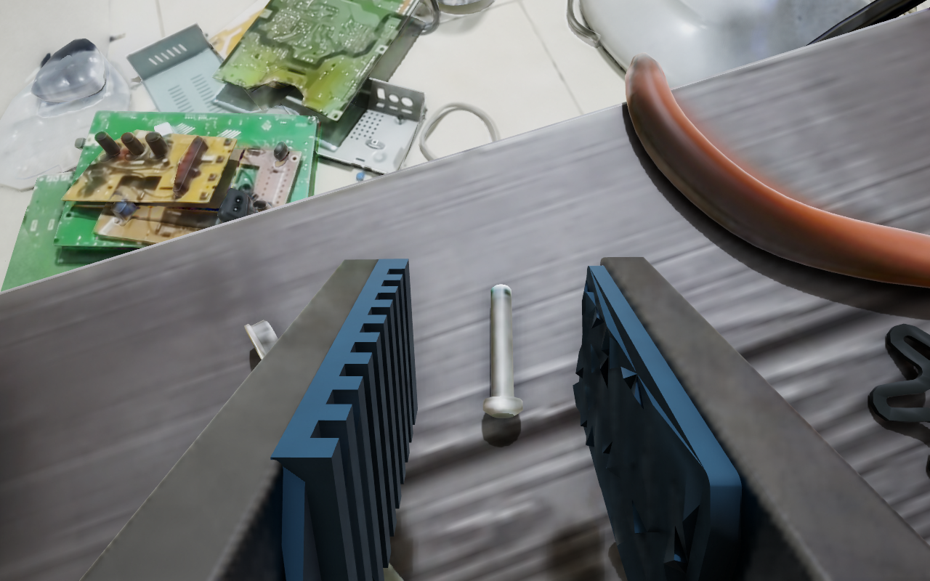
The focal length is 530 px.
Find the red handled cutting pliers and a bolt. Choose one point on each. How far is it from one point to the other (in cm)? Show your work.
Red handled cutting pliers: at (831, 240), depth ≈ 10.2 cm
Bolt: at (500, 359), depth ≈ 9.9 cm
Offset in the image plane ≈ 6.8 cm
Depth offset = 10.2 − 9.9 = 0.3 cm
Straight-line distance = √(offset in the image plane² + depth offset²) = √(6.8² + 0.3²) = 6.8 cm
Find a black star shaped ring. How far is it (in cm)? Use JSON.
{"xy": [899, 330], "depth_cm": 10.2}
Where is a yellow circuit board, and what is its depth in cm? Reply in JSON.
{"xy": [184, 171], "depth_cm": 51.6}
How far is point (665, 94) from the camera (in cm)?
11.8
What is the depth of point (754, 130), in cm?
12.3
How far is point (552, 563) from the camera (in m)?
0.09
